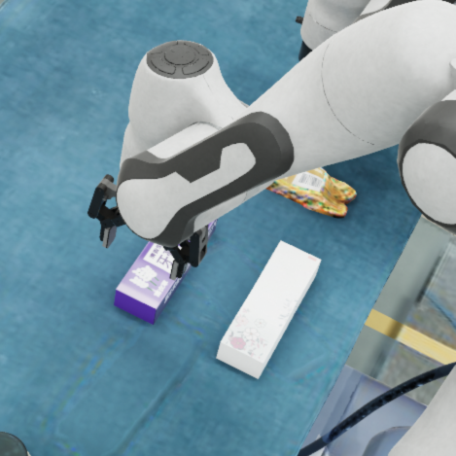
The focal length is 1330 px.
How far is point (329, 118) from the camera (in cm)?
113.1
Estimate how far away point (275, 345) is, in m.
1.68
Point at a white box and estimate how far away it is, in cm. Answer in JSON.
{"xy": [271, 319], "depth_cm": 167.4}
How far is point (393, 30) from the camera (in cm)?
105.9
